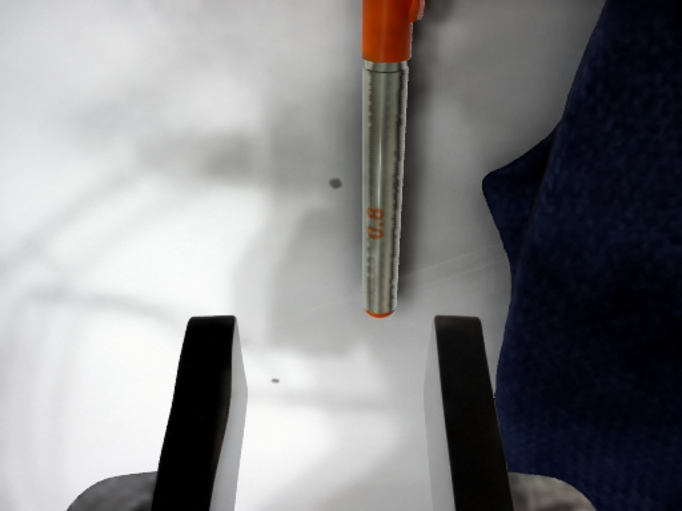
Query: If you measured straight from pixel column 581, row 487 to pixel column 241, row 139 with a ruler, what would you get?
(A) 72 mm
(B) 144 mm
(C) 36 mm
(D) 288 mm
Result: B
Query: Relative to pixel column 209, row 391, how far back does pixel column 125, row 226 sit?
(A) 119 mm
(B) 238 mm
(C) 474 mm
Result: A
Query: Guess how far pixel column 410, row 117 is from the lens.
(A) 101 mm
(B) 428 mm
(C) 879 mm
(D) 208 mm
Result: D
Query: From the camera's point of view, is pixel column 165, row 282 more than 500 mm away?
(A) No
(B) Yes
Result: A
